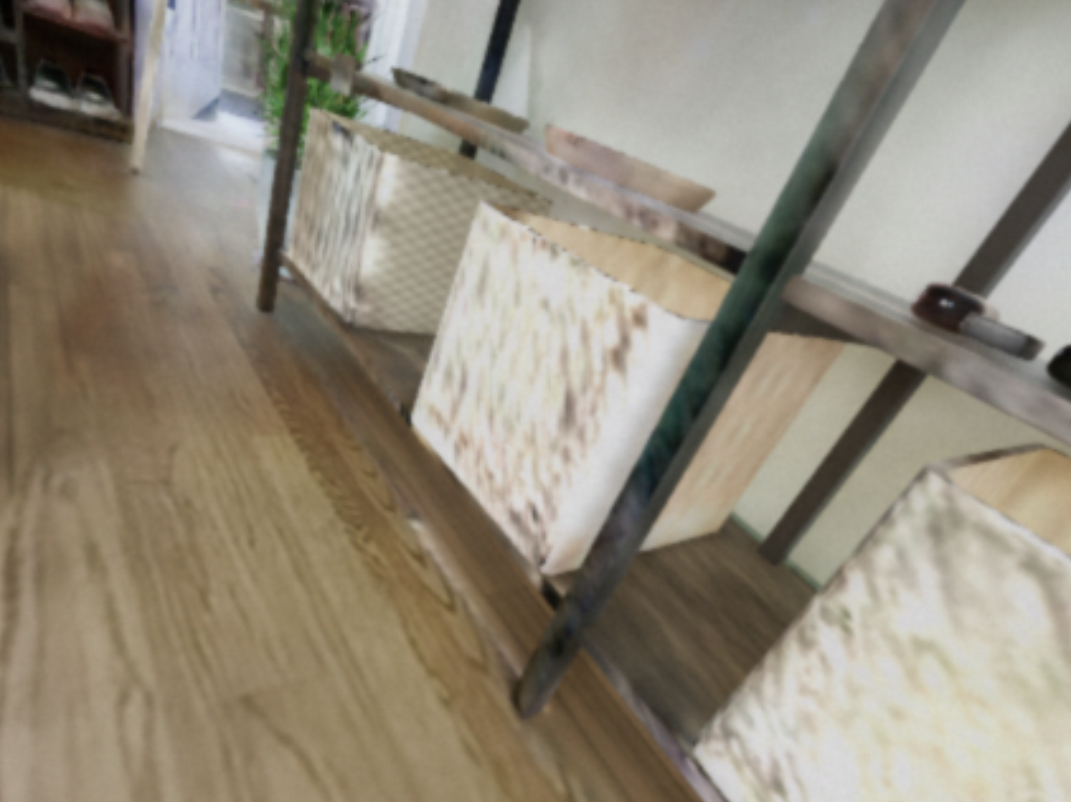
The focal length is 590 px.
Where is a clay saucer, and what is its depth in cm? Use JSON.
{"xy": [683, 199], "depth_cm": 53.1}
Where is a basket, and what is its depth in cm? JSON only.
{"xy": [1021, 716], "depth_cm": 26.5}
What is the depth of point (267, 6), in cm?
135.4
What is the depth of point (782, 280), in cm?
33.0
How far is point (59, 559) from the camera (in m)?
0.51
